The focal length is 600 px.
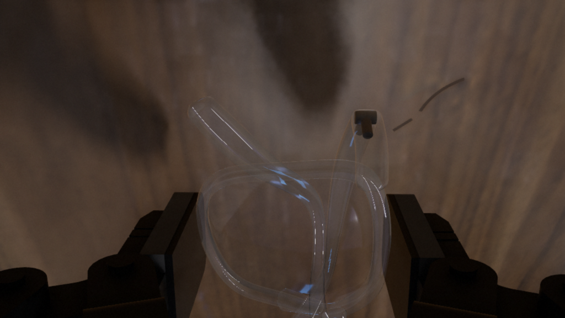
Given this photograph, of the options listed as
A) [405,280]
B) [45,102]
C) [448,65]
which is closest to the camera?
[405,280]

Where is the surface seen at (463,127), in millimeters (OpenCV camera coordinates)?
(58, -10, 191)

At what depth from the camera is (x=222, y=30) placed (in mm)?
147

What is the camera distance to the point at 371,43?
0.160 meters

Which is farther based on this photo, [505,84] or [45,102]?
[505,84]

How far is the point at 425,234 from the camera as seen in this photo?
127mm

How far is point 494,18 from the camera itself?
16.3cm

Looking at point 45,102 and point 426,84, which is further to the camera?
point 426,84

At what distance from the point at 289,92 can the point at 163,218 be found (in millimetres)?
53

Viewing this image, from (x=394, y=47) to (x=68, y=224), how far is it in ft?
0.363

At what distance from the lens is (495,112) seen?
0.189 meters

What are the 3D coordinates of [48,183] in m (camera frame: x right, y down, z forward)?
(-0.066, 0.007, 0.171)

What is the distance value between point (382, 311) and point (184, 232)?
0.524ft

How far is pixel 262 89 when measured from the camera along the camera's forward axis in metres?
0.163

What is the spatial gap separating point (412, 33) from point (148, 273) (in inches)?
3.74

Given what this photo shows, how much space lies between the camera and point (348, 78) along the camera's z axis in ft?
0.547

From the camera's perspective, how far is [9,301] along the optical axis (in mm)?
100
